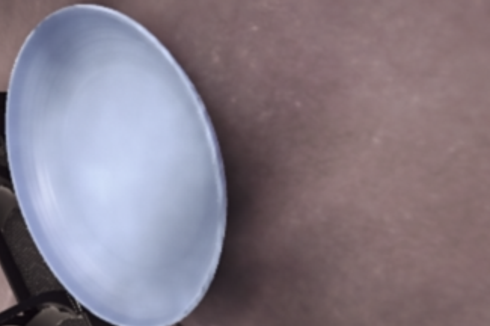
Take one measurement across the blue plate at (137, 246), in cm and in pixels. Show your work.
Actual size ≈ 19.5 cm
Opposite edges: (63, 7), (169, 325)
Size in the image = sqrt((169 - 63)^2 + (325 - 7)^2) = 335 px
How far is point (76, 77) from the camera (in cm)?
21.1
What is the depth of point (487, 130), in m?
0.11
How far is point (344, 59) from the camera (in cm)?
13.0
